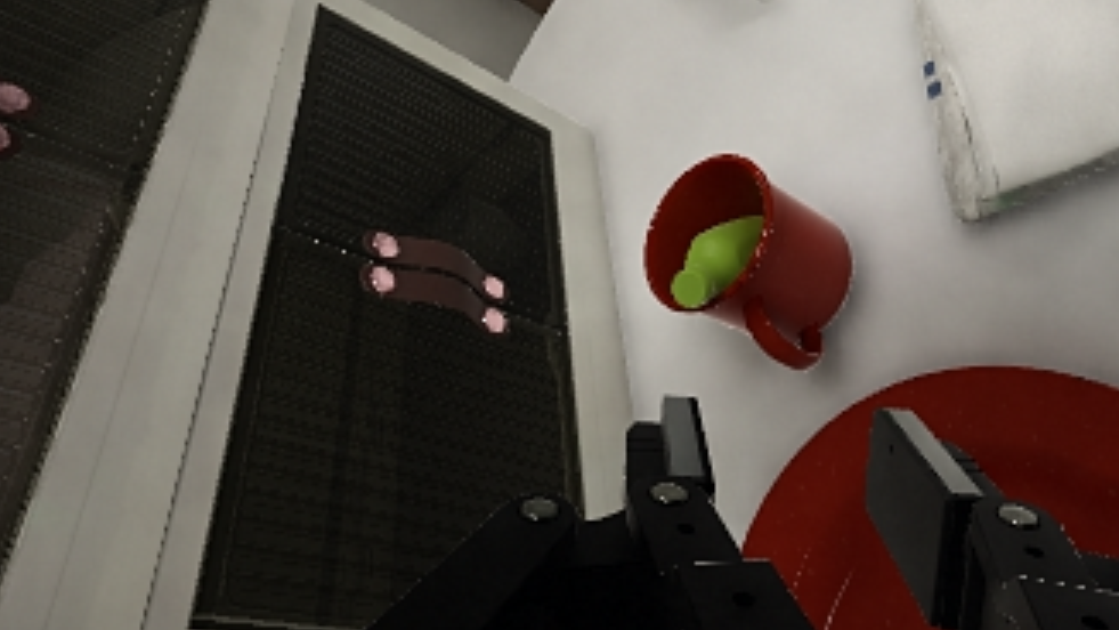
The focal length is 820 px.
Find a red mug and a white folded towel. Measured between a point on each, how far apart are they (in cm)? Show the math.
Red mug: at (792, 251), depth ≈ 40.9 cm
White folded towel: at (1062, 83), depth ≈ 37.5 cm
Difference across the image ≈ 14.1 cm
Depth difference = 40.9 - 37.5 = 3.4 cm
Total distance = √(difference across the image² + depth difference²) = √(14.1² + 3.4²) = 14.5 cm
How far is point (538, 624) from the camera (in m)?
0.096
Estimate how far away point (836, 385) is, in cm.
42.9
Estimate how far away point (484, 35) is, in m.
1.289
